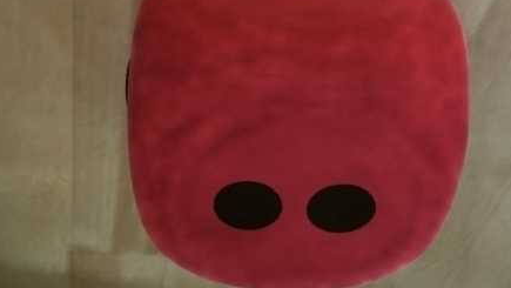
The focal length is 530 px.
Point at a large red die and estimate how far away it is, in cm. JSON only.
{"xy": [263, 94], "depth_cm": 10.6}
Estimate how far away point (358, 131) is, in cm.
11.0
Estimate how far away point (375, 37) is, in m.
0.109
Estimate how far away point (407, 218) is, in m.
0.126
